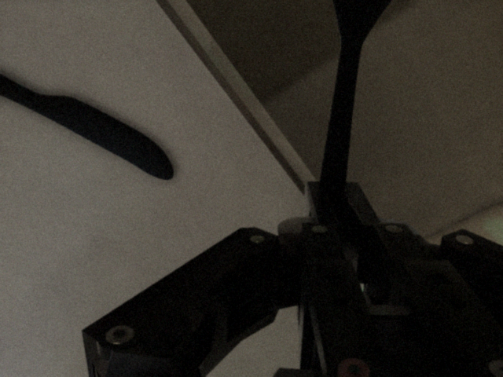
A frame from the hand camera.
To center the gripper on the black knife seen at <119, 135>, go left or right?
Left
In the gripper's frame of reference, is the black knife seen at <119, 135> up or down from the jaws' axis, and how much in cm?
Up: 1.8cm
